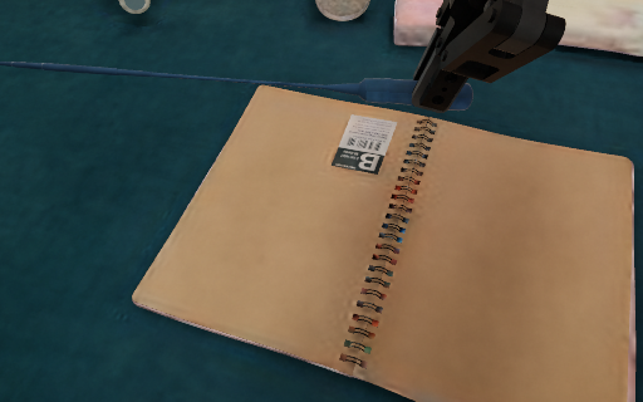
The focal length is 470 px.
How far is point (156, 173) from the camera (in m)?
0.368
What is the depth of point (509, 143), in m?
0.357
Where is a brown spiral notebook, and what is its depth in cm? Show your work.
Pixel: (389, 217)
Edges: (184, 210), (635, 302)
Size in pixels = sqrt((635 - 184)**2 + (302 - 210)**2) = 460 px
True size ~ 29.7 cm
Distance = focal length * true size / size in pixels = 470 * 29.7 / 460 = 30.3 cm
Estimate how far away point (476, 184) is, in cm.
33.7
